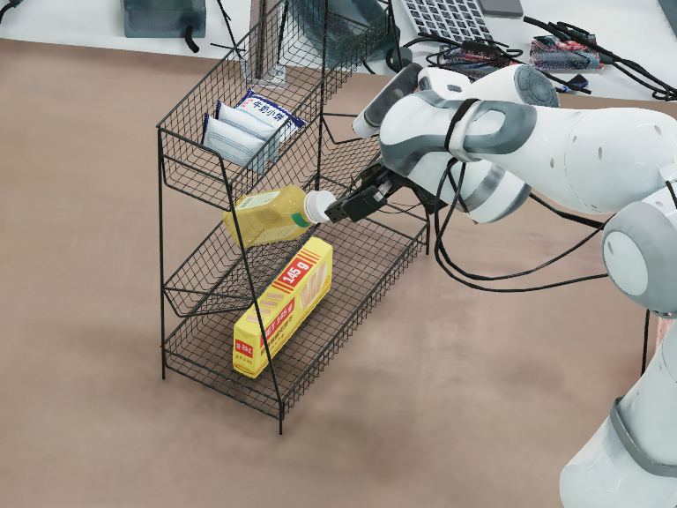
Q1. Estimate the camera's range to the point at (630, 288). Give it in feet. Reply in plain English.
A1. The range from the camera to the point at (630, 288) is 8.4 ft.

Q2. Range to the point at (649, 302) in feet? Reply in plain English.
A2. The depth of the point at (649, 302) is 8.4 ft.

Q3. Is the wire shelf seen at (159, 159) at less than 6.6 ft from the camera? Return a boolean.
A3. False

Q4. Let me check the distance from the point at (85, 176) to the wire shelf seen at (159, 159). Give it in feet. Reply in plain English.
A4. The distance separating the point at (85, 176) and the wire shelf seen at (159, 159) is roughly 1.8 ft.

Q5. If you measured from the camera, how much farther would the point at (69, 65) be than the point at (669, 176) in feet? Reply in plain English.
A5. Subtracting the depth of the point at (669, 176) from that of the point at (69, 65) gives 3.8 ft.

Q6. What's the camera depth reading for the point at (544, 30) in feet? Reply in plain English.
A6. The scene depth at the point at (544, 30) is 12.8 ft.

